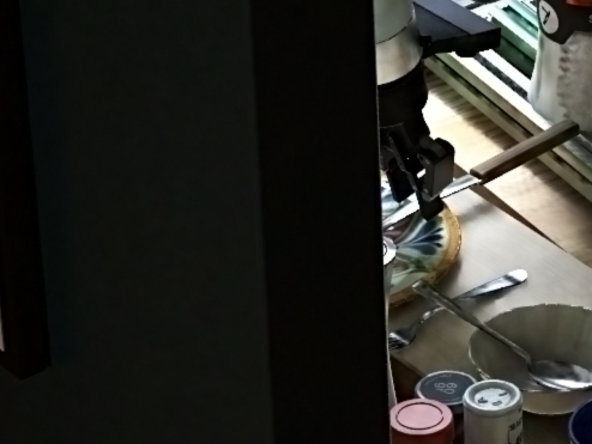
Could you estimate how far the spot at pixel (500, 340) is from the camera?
3.94 m
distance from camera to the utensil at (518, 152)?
4.24 m
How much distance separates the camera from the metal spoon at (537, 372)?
3.93 m
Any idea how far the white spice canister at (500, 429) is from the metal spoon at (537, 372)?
0.22 m
